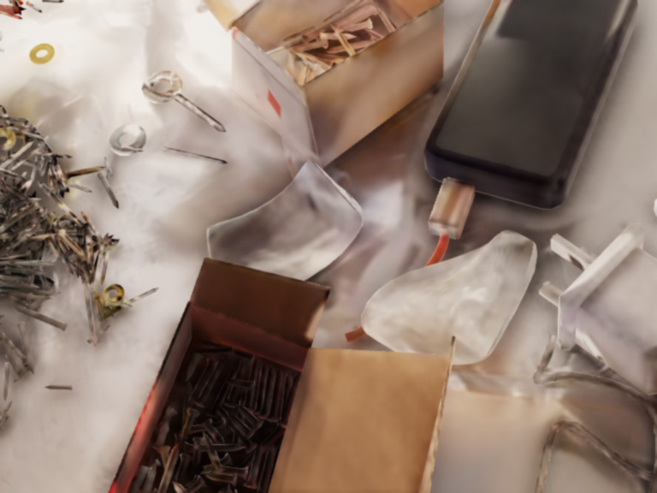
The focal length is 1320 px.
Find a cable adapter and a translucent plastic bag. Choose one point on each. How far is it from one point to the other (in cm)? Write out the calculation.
Cable adapter: pixel (452, 190), depth ≈ 57.5 cm
Translucent plastic bag: pixel (423, 318), depth ≈ 52.5 cm
Difference in the image plane ≈ 5.6 cm
Depth difference = 57.5 − 52.5 = 5.0 cm
Straight-line distance = √(difference in the image plane² + depth difference²) = √(5.6² + 5.0²) = 7.5 cm
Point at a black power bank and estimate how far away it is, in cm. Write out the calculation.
Location: (541, 107)
Edges: (463, 61), (599, 115)
Apparent size = √((599 − 463)² + (115 − 61)²) = 146 px
Physical size ≈ 6.6 cm
Depth = focal length × physical size ÷ apparent size = 1320 × 6.6 ÷ 146 = 59.7 cm
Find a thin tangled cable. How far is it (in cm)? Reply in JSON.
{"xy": [543, 473], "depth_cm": 50.6}
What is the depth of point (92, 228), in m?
0.592
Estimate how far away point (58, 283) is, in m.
0.578
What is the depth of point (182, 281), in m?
0.576
